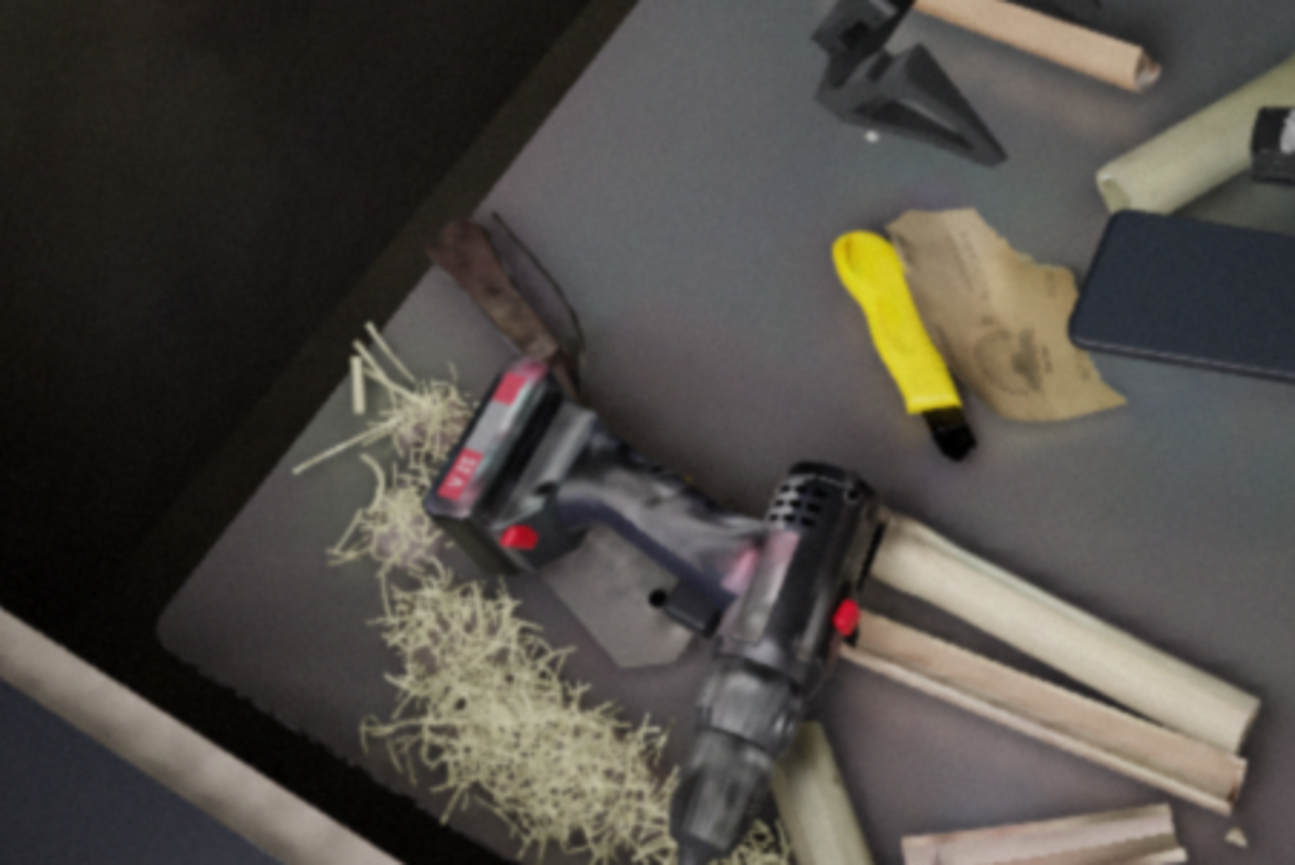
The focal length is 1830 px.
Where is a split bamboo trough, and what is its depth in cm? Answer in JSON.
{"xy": [1210, 771], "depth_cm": 85.5}
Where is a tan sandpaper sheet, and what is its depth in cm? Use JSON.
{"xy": [1009, 294], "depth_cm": 103.3}
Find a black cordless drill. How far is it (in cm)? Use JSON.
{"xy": [773, 602], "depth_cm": 85.0}
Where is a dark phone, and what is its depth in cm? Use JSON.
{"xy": [1175, 280], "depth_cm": 88.4}
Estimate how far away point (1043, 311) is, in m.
1.02
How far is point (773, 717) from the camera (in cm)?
83.0
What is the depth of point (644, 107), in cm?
115.0
